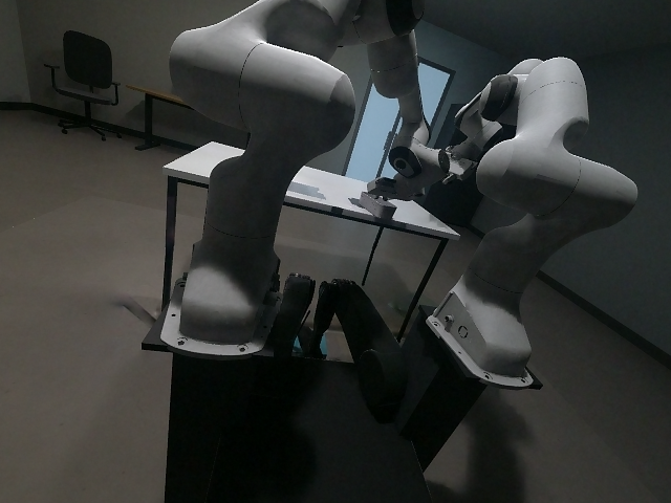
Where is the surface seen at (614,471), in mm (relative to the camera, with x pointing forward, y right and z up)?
(1265, 1266, -995)

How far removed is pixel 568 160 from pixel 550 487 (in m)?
1.359

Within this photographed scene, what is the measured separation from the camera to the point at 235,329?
1.278 ft

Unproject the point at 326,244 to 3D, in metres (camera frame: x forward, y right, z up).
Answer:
(2.624, -0.084, 0.064)

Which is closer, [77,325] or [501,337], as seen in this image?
[501,337]

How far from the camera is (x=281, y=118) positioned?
329mm

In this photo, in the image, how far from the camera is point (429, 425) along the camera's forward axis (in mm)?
661

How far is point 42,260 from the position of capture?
4.661 ft

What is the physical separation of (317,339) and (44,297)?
1.215 metres

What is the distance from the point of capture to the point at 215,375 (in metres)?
0.503

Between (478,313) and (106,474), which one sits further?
(106,474)

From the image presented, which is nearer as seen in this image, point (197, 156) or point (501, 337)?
point (501, 337)

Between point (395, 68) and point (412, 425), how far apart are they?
81.7 centimetres

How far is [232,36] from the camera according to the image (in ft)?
1.101

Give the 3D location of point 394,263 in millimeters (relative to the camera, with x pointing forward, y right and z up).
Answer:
(2685, 570, -116)

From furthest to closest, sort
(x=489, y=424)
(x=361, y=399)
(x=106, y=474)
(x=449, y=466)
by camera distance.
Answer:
(x=489, y=424)
(x=449, y=466)
(x=106, y=474)
(x=361, y=399)

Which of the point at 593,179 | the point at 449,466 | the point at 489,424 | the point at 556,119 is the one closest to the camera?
the point at 593,179

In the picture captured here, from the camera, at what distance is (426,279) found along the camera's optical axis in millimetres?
1330

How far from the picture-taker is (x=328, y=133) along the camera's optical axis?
339 mm

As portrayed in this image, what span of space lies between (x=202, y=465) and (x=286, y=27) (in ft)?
2.770

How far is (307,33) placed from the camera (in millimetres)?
379

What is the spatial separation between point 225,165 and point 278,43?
0.595 feet

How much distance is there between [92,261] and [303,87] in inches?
69.95
